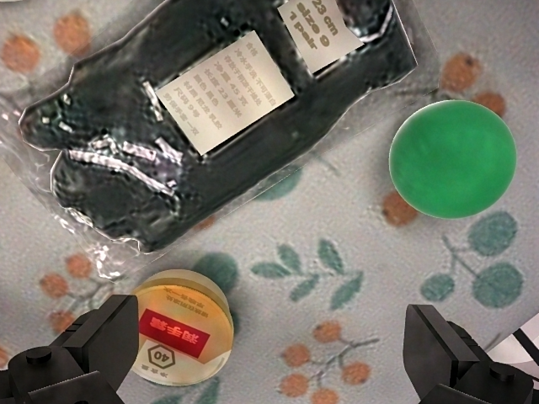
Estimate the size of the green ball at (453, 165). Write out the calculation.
Physical span ≈ 5.8 cm
Opposite edges: (453, 100), (453, 218)
Apparent span = 218 - 100 = 118 px
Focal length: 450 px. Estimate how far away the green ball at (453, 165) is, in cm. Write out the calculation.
Distance = focal length × physical span / apparent span = 450 × 5.8 / 118 = 22.1 cm
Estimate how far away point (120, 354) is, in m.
0.128
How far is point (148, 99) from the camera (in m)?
0.235
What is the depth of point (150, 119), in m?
0.238
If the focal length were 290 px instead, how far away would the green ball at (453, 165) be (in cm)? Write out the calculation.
Distance = focal length × physical span / apparent span = 290 × 5.8 / 118 = 14.3 cm
